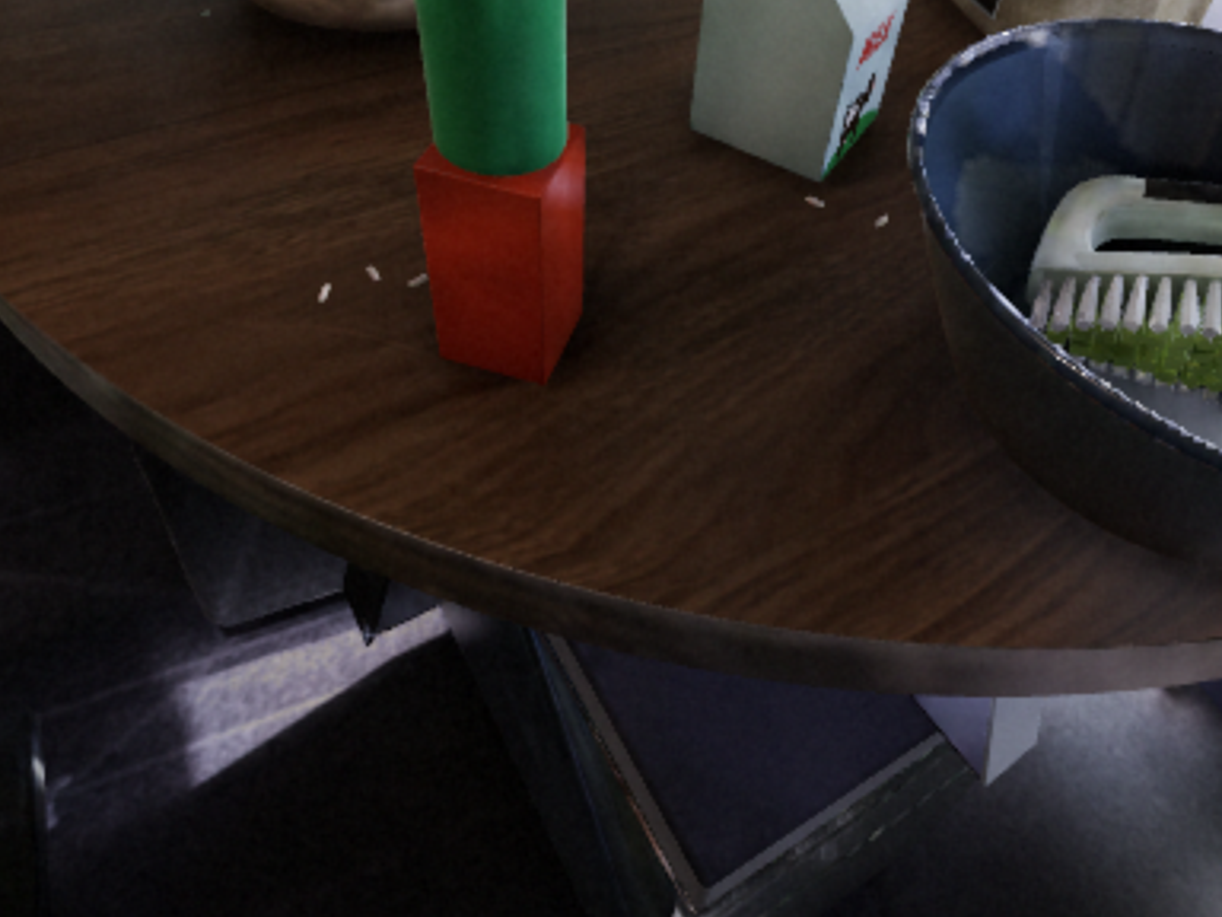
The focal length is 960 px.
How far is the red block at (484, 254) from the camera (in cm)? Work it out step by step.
True size: about 3.8 cm
Edges: (427, 254), (581, 254)
Size in pixels = 581 - 427 = 154 px
Depth = focal length * true size / size in pixels = 960 * 3.8 / 154 = 23.7 cm
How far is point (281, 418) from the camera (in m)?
0.23
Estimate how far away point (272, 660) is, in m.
1.26
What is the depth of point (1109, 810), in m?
1.25
